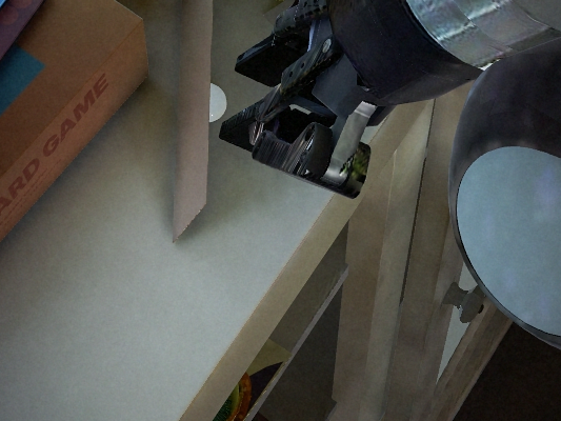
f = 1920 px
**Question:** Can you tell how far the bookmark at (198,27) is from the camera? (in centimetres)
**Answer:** Looks like 89 cm.

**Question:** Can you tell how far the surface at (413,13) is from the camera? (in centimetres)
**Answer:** Looks like 70 cm.

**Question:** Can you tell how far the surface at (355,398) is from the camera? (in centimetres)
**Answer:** Looks like 151 cm.

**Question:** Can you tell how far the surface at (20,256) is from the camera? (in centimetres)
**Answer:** Looks like 87 cm.

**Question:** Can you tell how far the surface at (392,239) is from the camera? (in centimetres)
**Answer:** Looks like 125 cm.

